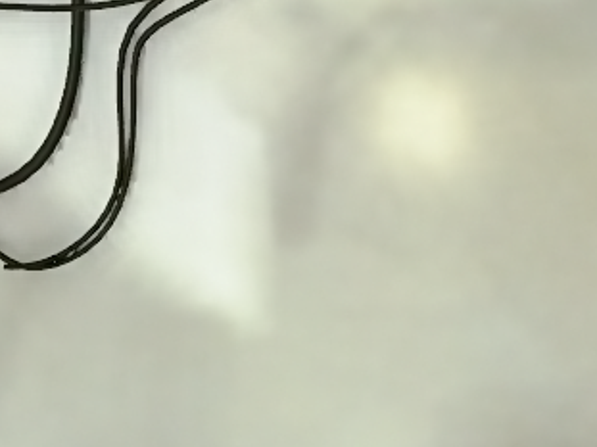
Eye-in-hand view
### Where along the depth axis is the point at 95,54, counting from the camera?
Looks like 15.7 centimeters.

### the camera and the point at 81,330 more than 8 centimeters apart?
Yes

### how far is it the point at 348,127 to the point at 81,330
Somewhere around 7.5 centimeters.

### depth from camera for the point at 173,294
16.9 centimeters.

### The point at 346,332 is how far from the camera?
That's 16.4 centimeters.

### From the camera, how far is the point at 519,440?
Approximately 16.4 centimeters.

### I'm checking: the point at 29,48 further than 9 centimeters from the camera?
Yes

